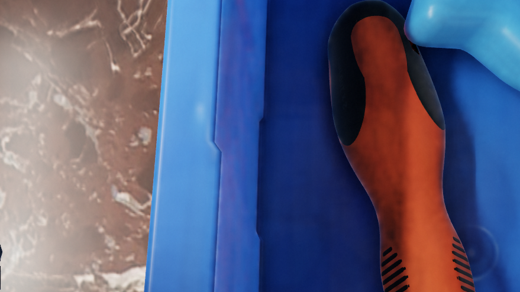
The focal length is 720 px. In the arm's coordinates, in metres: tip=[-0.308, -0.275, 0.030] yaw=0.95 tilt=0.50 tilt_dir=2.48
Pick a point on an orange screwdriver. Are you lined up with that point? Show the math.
Orange screwdriver: at (396, 132)
Spot straight below the gripper: (277, 260)
Offset right in the image ≈ 0.031 m
Offset up in the image ≈ 0.033 m
Image right, in the arm's axes = (cos(yaw), sin(yaw)) = (cos(0.95), sin(0.95)) = (0.582, 0.813)
Image up, in the arm's axes = (-sin(yaw), cos(yaw)) = (-0.813, 0.582)
Move = offset right * image right + offset up * image up = 0.031 * (0.582, 0.813) + 0.033 * (-0.813, 0.582) = (-0.009, 0.044) m
New position = tip + move = (-0.308, -0.275) + (-0.009, 0.044) = (-0.317, -0.231) m
Distance to move = sqrt((-0.009)^2 + 0.044^2) = 0.045 m
Lined up (within 0.02 m)? 0.045 >= 0.02, so no
